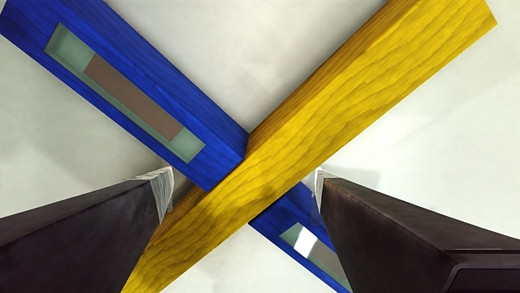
**Question:** Report the horizontal and vertical correction that brings the gripper in line with the point at column 248, row 121. In centimeters, please.
**Answer:** 0.3 centimetres to the right, 2.0 centimetres up

**Question:** How far past the fingertips, in the pointing direction, is the point at column 503, row 101? In centimeters, please.
**Answer:** 2.4 centimetres

**Question:** Estimate how far the point at column 503, row 101 sits to the left or right of the gripper tips. In centimeters, please.
**Answer:** 14.0 centimetres to the right

**Question:** Tool tip moves 1.3 centimetres along its heading. Still short of the point at column 248, row 121 afterwards? True or false?
**Answer:** true

**Question:** How far from the camera would you say the point at column 304, row 279 is? In centimeters, please.
**Answer:** 19.0 centimetres

**Question:** Give the horizontal offset in the image from the fingertips to the point at column 304, row 279. In centimeters, please.
**Answer:** 4.4 centimetres to the right

